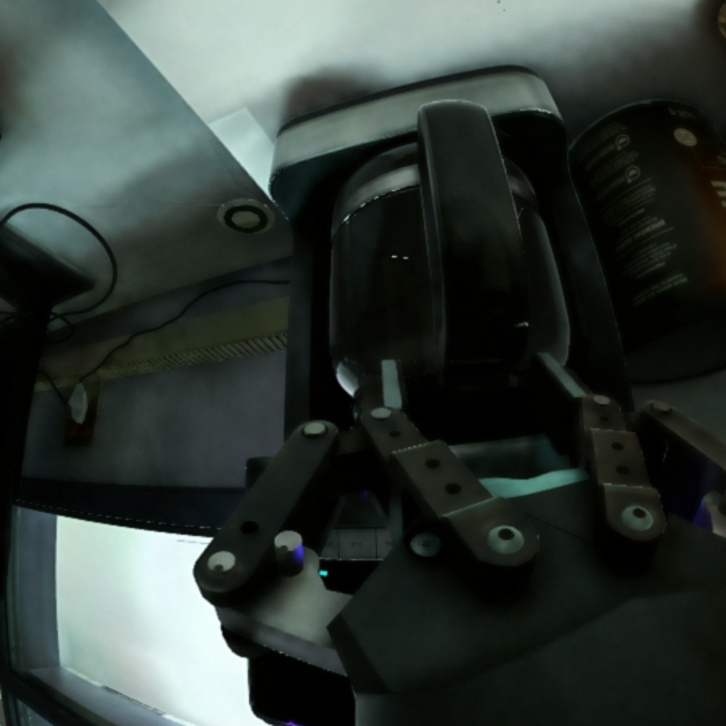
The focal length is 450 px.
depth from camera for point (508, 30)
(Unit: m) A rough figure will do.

~0.21m

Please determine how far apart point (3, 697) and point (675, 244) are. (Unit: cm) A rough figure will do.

~150cm

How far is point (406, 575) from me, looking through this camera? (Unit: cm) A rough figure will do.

~7cm

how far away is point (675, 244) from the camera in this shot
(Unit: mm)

~214mm

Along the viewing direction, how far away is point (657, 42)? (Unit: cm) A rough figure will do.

~19cm

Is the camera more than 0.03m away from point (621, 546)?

Yes

